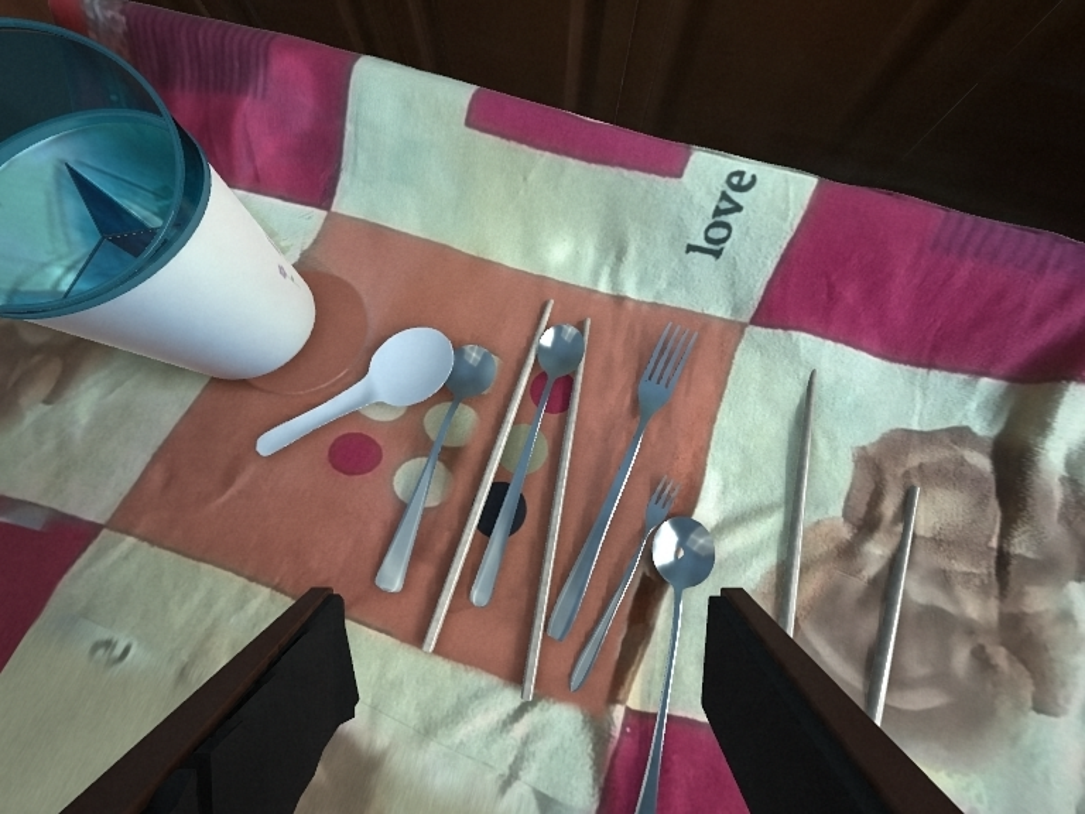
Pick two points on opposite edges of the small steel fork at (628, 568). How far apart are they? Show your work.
Actual size: about 14.0 cm
Endpoints: (569, 689), (672, 479)
Size in the image = sqrt((672 - 569)^2 + (689 - 479)^2) = 234 px
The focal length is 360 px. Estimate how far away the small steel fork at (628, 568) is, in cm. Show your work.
Distance from the camera = focal length * actual size / size in the image = 360 * 14.0 / 234 = 21.5 cm
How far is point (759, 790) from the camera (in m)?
0.05
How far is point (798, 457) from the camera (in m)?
0.25
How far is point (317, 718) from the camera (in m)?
0.06
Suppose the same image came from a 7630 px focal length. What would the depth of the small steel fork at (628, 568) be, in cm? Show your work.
Distance from the camera = focal length * actual size / size in the image = 7630 * 14.0 / 234 = 456.5 cm
